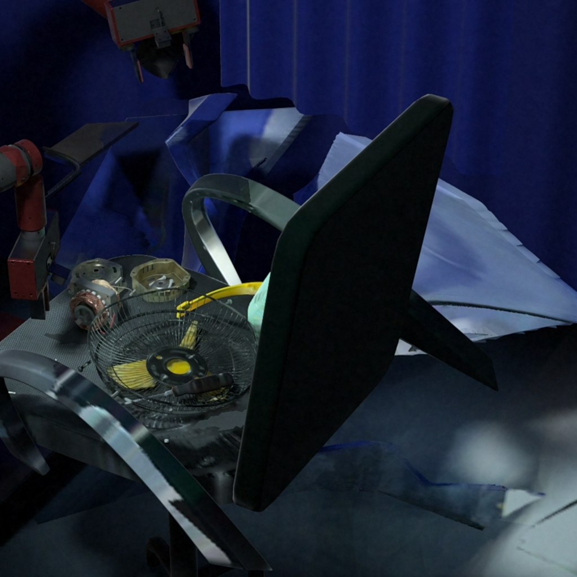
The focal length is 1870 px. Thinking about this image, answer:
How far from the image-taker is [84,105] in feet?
14.048

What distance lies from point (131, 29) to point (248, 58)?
0.738 ft

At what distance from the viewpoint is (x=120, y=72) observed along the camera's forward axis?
4165 mm

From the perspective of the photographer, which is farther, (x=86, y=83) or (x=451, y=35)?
(x=86, y=83)

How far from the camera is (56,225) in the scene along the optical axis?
3.072 meters

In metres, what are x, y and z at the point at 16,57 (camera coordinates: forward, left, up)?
(4.249, 0.620, 0.526)

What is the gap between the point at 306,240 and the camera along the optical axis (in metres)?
2.563

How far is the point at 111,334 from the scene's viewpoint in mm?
3225

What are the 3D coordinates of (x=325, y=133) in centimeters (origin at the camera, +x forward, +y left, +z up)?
(419.2, -8.3, 34.7)

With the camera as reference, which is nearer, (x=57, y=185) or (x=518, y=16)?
(x=57, y=185)

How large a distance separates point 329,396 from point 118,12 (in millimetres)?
861

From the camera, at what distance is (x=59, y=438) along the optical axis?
9.950 feet

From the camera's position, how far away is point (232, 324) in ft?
10.466

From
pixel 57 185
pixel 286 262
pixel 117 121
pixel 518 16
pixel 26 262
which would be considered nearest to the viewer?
pixel 286 262

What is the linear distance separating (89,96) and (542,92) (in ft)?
3.401

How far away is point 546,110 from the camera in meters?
3.999

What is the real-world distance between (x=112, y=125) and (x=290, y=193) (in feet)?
2.459
